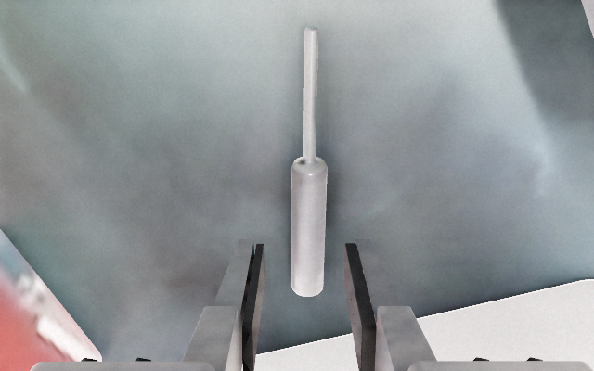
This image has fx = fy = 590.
- closer to viewer the spot at (221, 300) vs the spot at (61, 352): the spot at (221, 300)
- the spot at (46, 287)/the spot at (244, 277) closer to camera: the spot at (244, 277)
- 3D distance between the spot at (244, 277) and the grey cylinder at (306, 223): 4.3 cm
- the spot at (61, 352) ↔ the spot at (20, 353) distance: 2.1 cm
- the spot at (46, 287) ↔ the spot at (47, 325) distance: 1.3 cm
